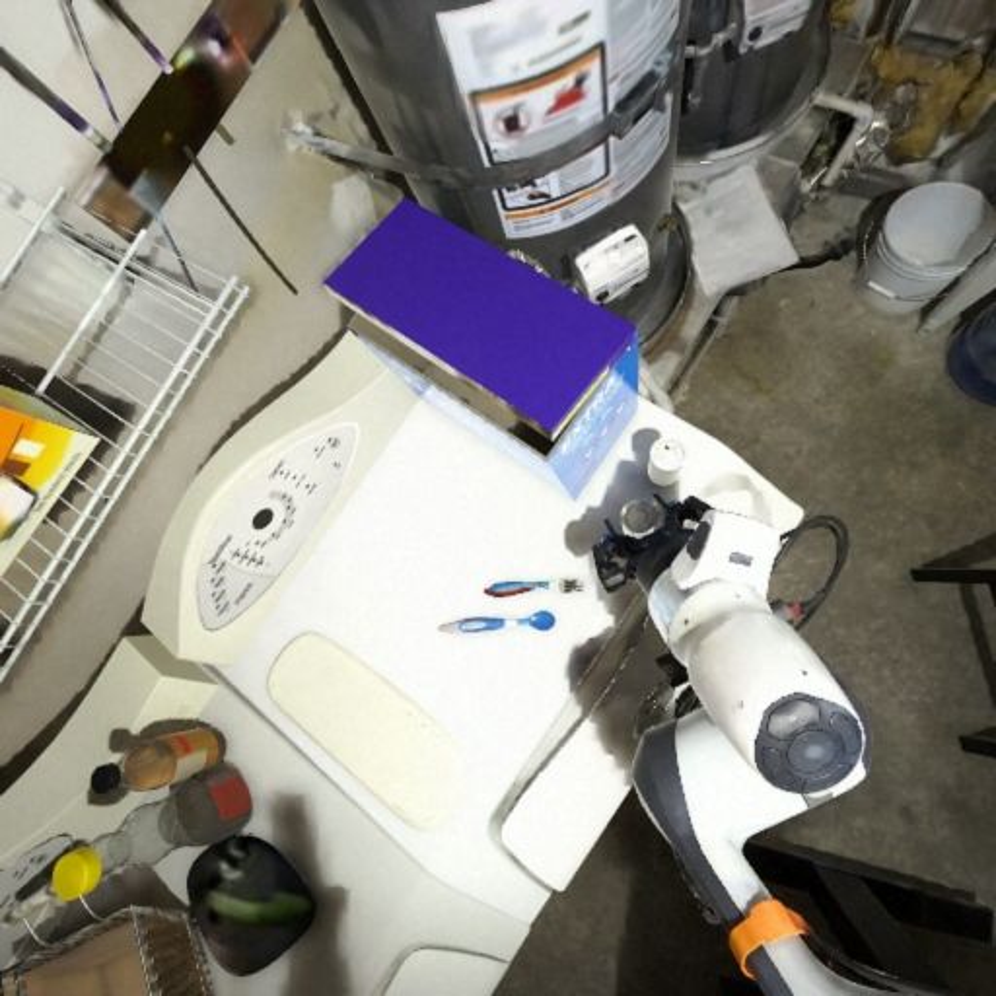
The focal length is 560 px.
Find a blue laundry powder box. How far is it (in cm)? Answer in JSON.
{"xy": [495, 356], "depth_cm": 51.8}
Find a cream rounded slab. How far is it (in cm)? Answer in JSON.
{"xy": [378, 734], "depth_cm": 76.2}
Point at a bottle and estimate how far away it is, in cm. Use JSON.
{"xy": [189, 810], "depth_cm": 69.8}
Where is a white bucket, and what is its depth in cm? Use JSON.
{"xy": [952, 214], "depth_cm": 145.3}
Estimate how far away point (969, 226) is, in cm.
143.1
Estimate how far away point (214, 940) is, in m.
0.750
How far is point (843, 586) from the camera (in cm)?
149.1
